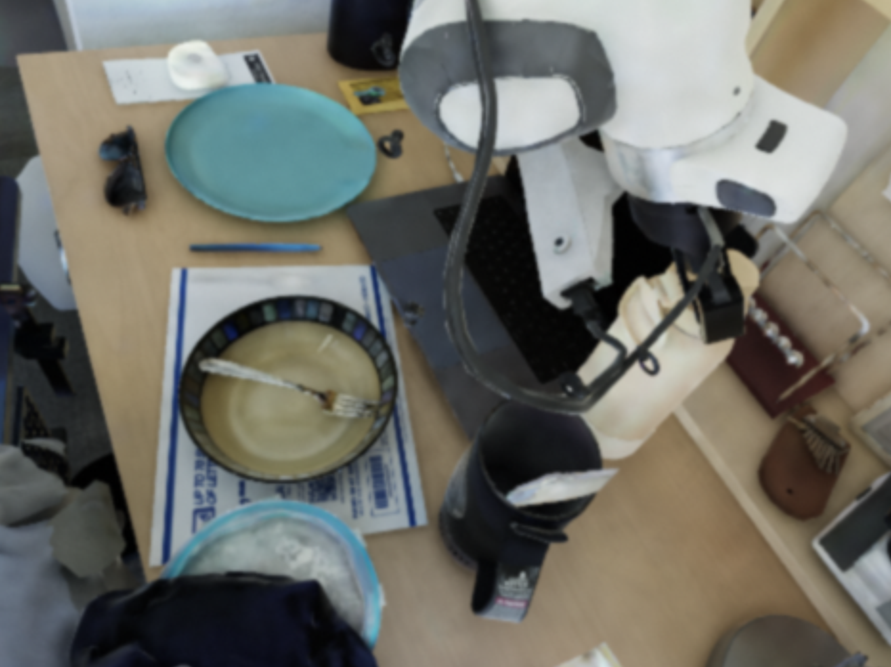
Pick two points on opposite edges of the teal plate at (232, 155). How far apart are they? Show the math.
Physical span ~ 26.7 cm
Opposite edges: (164, 151), (376, 151)
Span in the image = 376 - 164 = 212 px
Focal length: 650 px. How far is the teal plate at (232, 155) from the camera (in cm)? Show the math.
Distance = focal length * physical span / span in the image = 650 * 26.7 / 212 = 81.9 cm
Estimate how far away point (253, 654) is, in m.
0.43
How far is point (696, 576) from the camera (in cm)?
66.6
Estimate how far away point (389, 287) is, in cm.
77.8
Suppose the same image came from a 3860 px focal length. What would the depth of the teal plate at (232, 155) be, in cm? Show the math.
Distance = focal length * physical span / span in the image = 3860 * 26.7 / 212 = 486.1 cm
